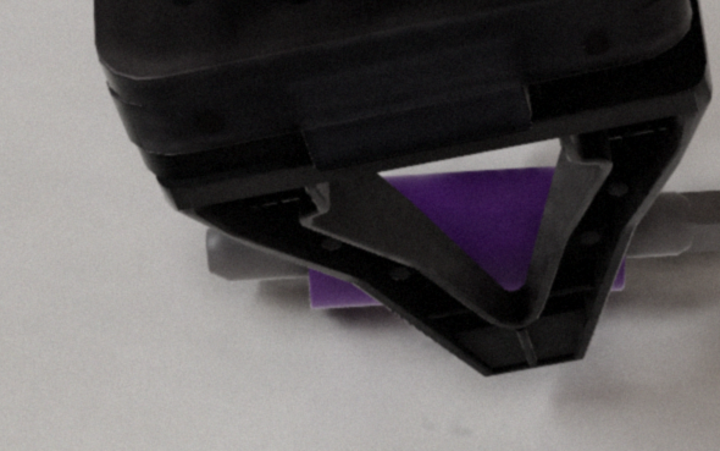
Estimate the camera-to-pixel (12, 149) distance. 54.8 cm
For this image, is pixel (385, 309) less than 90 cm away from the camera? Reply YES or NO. YES
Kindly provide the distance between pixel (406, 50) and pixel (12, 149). 14.6 cm
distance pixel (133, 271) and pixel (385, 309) 3.7 cm
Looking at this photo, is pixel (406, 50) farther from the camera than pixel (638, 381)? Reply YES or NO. NO
